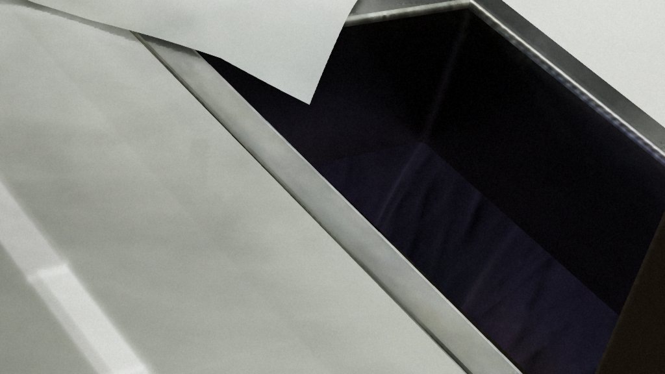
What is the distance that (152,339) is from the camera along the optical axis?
49.3 centimetres

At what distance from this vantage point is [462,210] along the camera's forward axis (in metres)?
0.950

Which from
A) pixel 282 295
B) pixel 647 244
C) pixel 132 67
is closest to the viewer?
pixel 282 295

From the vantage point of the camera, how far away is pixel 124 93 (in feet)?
1.981

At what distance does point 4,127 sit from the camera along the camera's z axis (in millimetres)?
568

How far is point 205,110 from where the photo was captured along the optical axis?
0.607m

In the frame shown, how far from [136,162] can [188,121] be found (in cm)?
3.7

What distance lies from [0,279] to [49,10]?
6.84 inches

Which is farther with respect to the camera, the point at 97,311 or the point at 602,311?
the point at 602,311

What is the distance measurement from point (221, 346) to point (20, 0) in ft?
0.692

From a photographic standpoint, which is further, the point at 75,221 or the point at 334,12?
the point at 334,12

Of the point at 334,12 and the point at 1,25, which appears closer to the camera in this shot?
the point at 1,25

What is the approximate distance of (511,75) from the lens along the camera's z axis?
72.1 centimetres

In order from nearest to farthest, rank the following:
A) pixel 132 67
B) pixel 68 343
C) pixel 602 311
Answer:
pixel 68 343 < pixel 132 67 < pixel 602 311

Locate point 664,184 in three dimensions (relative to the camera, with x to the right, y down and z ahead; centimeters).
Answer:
(13.8, -0.1, 66.3)

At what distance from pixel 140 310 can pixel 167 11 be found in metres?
0.182

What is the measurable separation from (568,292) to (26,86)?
1.651 feet

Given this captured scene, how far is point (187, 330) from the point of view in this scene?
0.501 m

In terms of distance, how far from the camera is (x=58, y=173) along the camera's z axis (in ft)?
1.814

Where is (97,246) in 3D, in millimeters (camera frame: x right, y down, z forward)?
(-77, 20, 525)

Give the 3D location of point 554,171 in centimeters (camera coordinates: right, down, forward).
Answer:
(9.9, -0.7, 70.9)

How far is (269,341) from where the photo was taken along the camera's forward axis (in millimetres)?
505

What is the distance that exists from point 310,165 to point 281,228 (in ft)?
0.137
